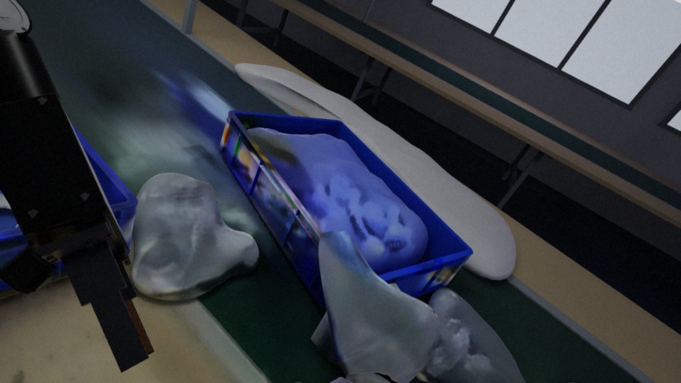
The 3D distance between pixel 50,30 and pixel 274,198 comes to 1.012 m.
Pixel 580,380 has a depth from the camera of 0.914 m.
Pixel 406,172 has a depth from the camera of 1.285 m.
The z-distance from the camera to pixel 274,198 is 0.873 m.
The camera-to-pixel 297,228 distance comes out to 0.811 m.
